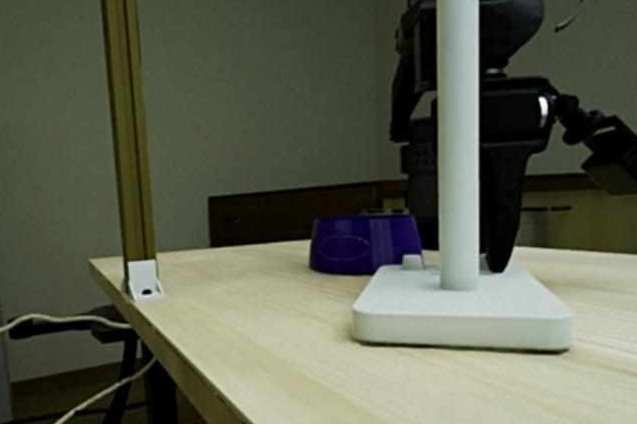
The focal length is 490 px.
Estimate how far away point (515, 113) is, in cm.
24.6
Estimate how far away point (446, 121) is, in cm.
21.6
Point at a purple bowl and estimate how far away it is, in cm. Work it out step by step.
Pixel: (371, 239)
Edge pixels: (310, 245), (421, 245)
Span in pixels = 421 - 310 = 111 px
Actual span ≈ 8.7 cm
Depth = focal length · actual span / span in pixels = 490 · 8.7 / 111 = 38.4 cm
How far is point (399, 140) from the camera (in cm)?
50.1
